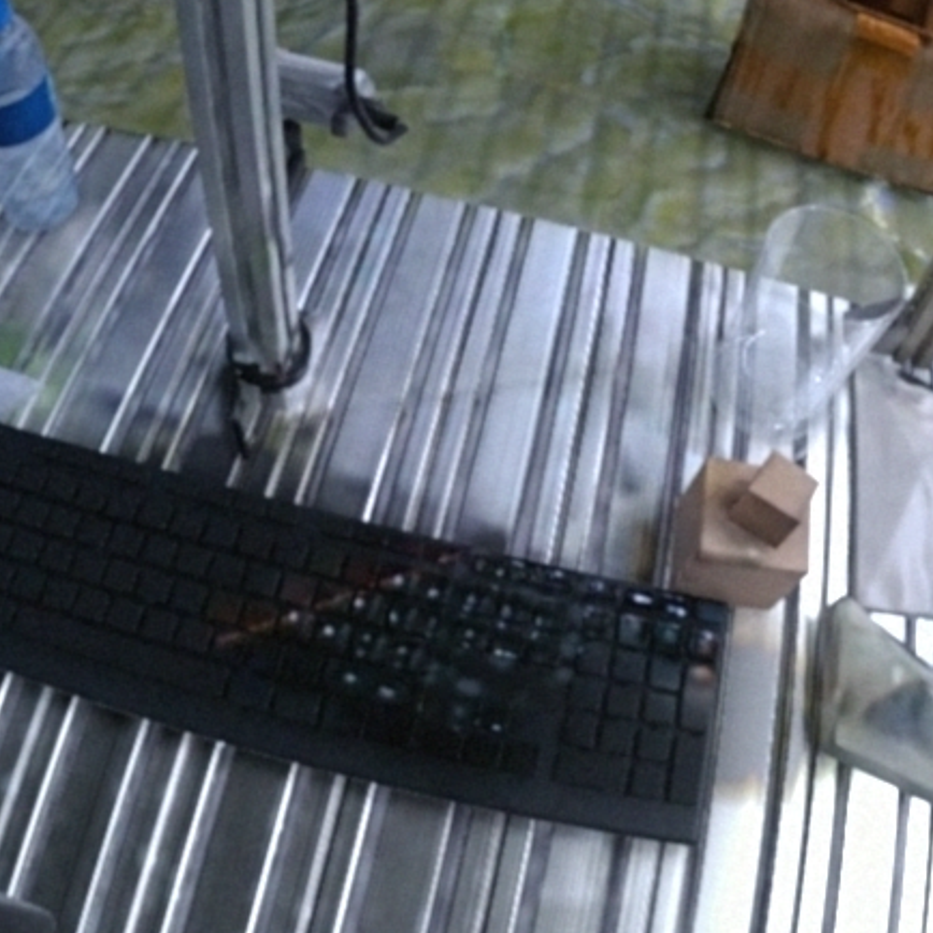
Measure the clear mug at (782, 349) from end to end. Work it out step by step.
Real span ~ 14.6 cm
Opposite edges: (735, 425), (865, 221)
Span in pixels = sqrt((865 - 735)**2 + (425 - 221)**2) = 242 px
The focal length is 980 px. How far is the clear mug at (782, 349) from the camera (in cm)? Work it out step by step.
Distance = focal length * real span / span in pixels = 980 * 14.6 / 242 = 59.1 cm
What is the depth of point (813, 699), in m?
0.505
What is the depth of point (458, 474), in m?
0.570
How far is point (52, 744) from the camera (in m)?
0.441
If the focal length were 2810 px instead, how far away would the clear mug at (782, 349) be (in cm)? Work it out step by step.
Distance = focal length * real span / span in pixels = 2810 * 14.6 / 242 = 169.5 cm
